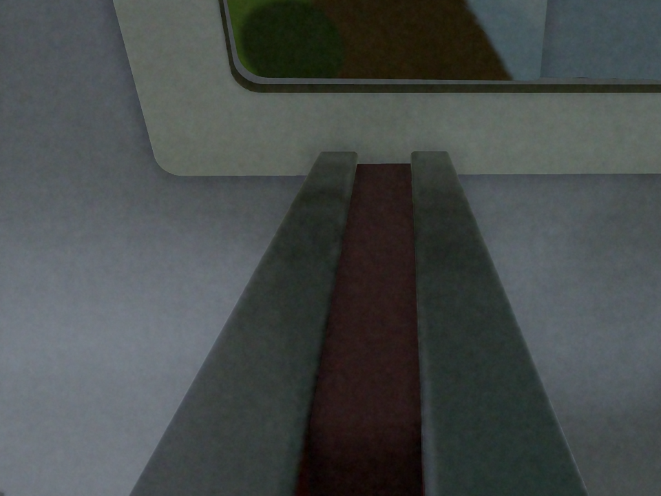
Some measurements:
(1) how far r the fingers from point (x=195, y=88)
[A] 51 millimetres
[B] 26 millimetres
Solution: B
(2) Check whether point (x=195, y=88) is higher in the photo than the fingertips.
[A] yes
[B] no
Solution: A
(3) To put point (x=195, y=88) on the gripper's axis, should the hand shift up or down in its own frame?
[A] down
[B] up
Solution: B
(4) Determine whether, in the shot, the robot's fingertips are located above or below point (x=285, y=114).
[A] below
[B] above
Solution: A
